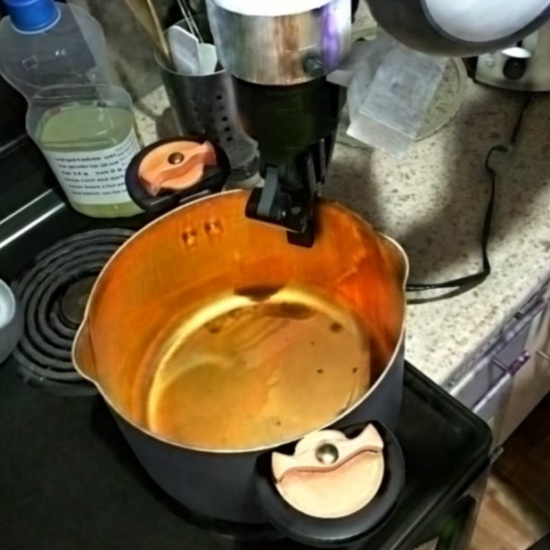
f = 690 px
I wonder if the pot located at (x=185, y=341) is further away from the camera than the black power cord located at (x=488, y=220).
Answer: no
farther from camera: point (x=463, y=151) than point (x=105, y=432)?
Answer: yes
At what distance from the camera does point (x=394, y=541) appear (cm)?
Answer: 53.8 cm
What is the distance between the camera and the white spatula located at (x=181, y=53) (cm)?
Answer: 71.9 cm
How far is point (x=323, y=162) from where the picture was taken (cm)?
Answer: 51.9 cm
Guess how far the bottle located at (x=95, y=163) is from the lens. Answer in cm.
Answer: 71.4 cm
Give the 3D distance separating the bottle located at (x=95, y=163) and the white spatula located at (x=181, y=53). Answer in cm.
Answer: 14.6 cm
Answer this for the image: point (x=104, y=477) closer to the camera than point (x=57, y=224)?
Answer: yes
